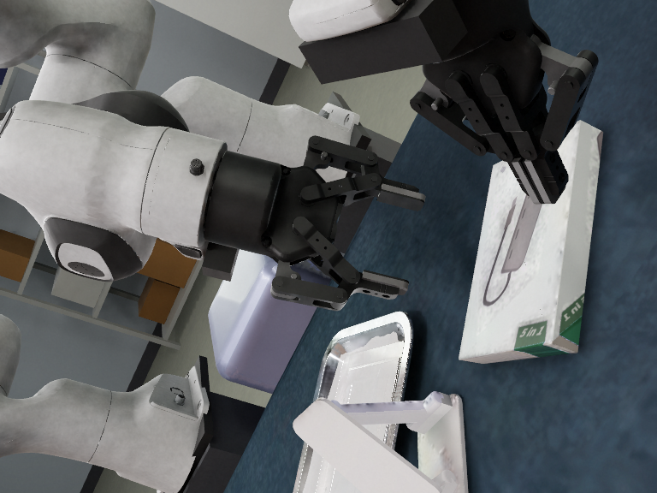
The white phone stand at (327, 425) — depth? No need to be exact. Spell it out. sixty-two centimetres
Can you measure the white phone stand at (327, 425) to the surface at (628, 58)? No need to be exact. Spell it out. thirty-six centimetres
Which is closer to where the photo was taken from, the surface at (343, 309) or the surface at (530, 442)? the surface at (530, 442)
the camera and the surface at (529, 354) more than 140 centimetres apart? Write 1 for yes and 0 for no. 0
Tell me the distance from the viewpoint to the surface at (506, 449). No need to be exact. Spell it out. fifty-seven centimetres
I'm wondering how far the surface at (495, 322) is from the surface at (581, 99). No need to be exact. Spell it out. twenty centimetres
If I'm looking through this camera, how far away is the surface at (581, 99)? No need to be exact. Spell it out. forty-five centimetres
